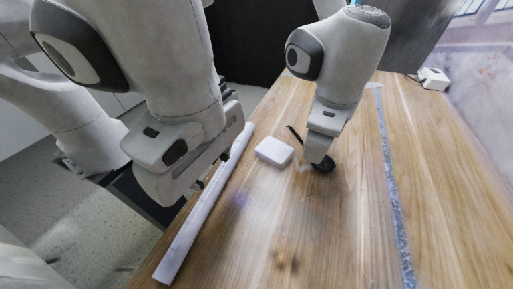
Operator: How wide is the white box seen at (274, 150), so I know how far to open the claw?
Robot: roughly 10.1 cm
Operator: Who is nearer to the camera, the white power strip box seen at (430, 81) or the white box seen at (274, 150)?
Robot: The closer one is the white box.
Operator: Calculate the distance from the white power strip box seen at (430, 81) to the white box seen at (274, 150).
Robot: It's about 80.5 cm.
